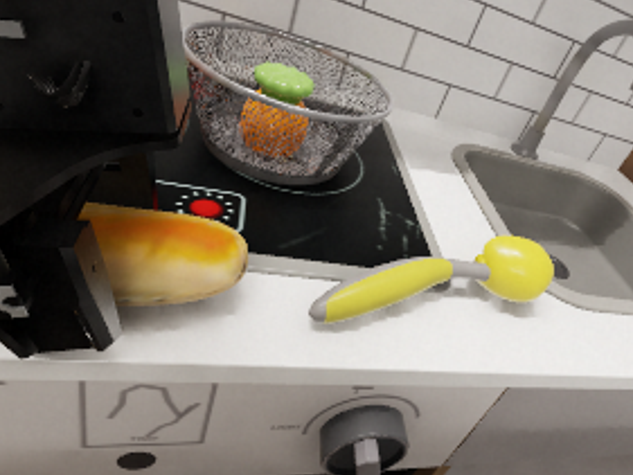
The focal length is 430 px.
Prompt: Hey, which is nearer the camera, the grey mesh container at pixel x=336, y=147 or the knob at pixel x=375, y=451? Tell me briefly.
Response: The knob sits closer.

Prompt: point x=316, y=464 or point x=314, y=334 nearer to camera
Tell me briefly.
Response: Point x=314, y=334 is nearer.

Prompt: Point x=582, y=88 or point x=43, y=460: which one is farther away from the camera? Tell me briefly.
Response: Point x=582, y=88 is deeper.

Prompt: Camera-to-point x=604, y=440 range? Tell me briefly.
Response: Maybe 26.3 centimeters.

